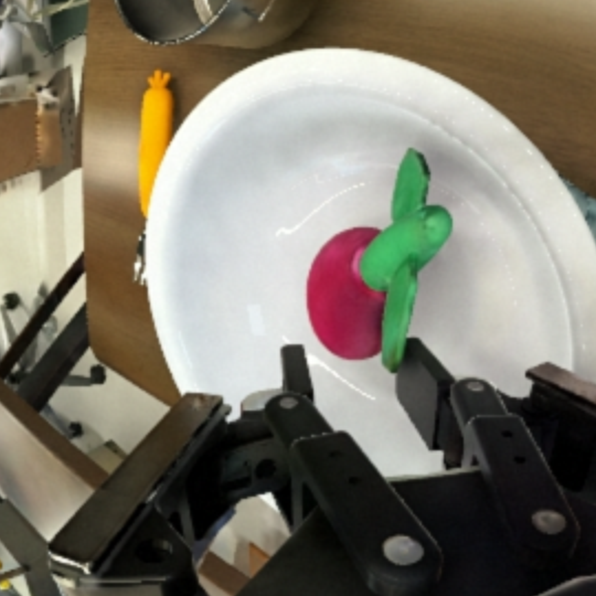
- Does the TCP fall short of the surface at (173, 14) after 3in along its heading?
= Yes
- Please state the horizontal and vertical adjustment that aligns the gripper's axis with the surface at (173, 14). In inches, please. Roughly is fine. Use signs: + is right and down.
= -3, -6
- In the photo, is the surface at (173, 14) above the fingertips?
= Yes
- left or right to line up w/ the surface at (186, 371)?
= left
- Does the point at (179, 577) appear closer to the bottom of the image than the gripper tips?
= Yes
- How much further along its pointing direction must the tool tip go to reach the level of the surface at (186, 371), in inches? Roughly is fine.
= 3
